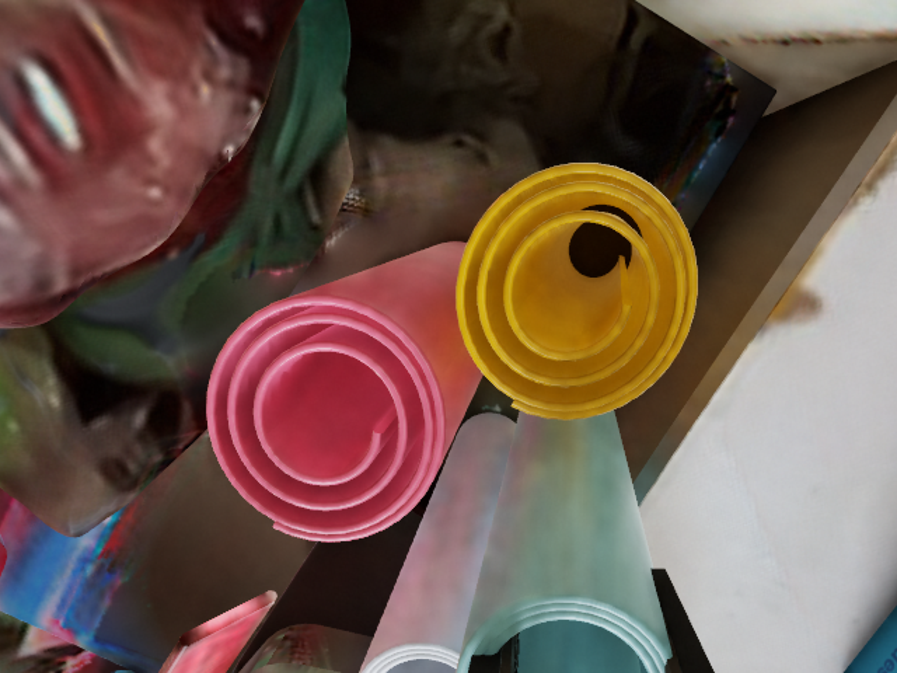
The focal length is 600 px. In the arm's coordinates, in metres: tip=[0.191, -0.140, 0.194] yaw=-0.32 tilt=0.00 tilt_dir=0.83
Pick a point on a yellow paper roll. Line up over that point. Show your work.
Yellow paper roll: pixel (524, 295)
Where the gripper would land: (551, 390)
Offset right in the picture: about -0.013 m
Offset up in the picture: about 0.075 m
Picture right, in the arm's axes = (cos(yaw), sin(yaw)) = (cos(-0.32), sin(-0.32)) = (0.949, -0.315)
Picture up, in the arm's axes = (-sin(yaw), cos(yaw)) = (0.315, 0.949)
Move = offset right * picture right + offset up * picture up = -0.013 * (0.949, -0.315) + 0.075 * (0.315, 0.949) = (0.011, 0.075) m
Goal = tip + move = (0.191, -0.140) + (0.011, 0.075) = (0.202, -0.065) m
Distance to move = sqrt(0.011^2 + 0.075^2) = 0.076 m
Lined up before moving (within 0.02 m)? 0.076 >= 0.02, so no
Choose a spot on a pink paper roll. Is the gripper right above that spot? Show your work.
Pink paper roll: pixel (314, 408)
Where the gripper would land: (551, 390)
Offset right in the picture: about -0.076 m
Offset up in the picture: about 0.040 m (as if seen from straight overhead; perspective puts the point's pixel below the landing spot)
Picture right, in the arm's axes = (cos(yaw), sin(yaw)) = (cos(-0.32), sin(-0.32)) = (0.949, -0.315)
Picture up, in the arm's axes = (-sin(yaw), cos(yaw)) = (0.315, 0.949)
Move = offset right * picture right + offset up * picture up = -0.076 * (0.949, -0.315) + 0.040 * (0.315, 0.949) = (-0.060, 0.062) m
Goal = tip + move = (0.191, -0.140) + (-0.060, 0.062) = (0.131, -0.078) m
Distance to move = sqrt((-0.060)^2 + 0.062^2) = 0.086 m
Lined up (within 0.02 m)? 0.086 >= 0.02, so no
